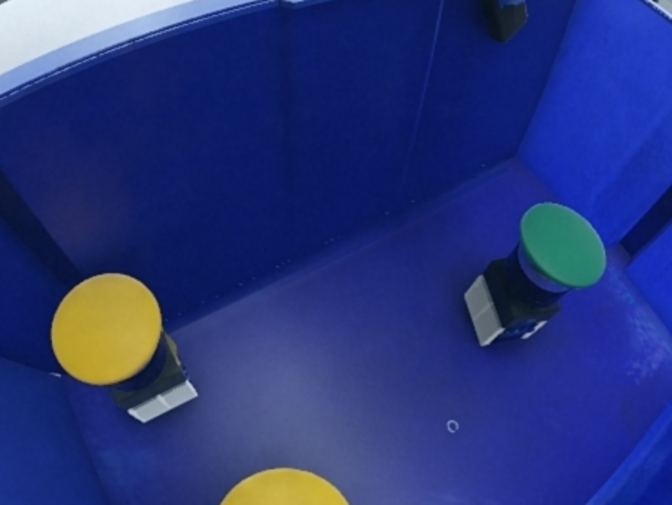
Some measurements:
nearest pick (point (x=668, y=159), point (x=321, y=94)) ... Point (x=321, y=94)
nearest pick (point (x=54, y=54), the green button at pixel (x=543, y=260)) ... Point (x=54, y=54)
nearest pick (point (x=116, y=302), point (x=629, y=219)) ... Point (x=116, y=302)
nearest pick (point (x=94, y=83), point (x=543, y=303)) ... Point (x=94, y=83)
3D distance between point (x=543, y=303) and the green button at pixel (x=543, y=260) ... 31 mm
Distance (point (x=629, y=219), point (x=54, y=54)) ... 300 mm
